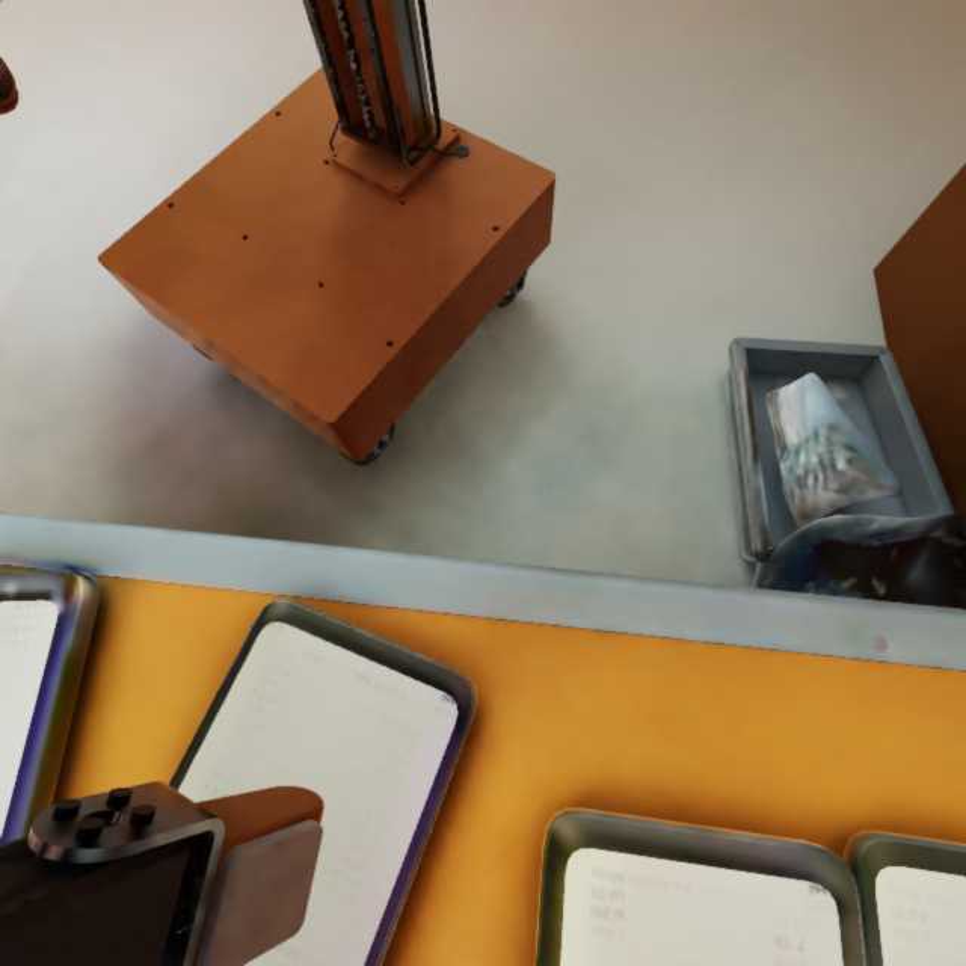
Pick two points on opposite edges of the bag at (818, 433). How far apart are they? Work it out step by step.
True size ≈ 23.2 cm
Edges: (796, 380), (848, 503)
Size in the image = sqrt((848 - 796)^2 + (503 - 380)^2) = 134 px
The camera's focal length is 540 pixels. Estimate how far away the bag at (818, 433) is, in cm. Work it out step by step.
Depth = focal length * true size / size in the image = 540 * 23.2 / 134 = 93.5 cm
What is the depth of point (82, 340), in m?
1.300
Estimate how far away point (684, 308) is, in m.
1.238
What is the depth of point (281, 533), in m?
1.099
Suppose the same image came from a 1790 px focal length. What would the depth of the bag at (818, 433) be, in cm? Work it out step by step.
Depth = focal length * true size / size in the image = 1790 * 23.2 / 134 = 309.9 cm
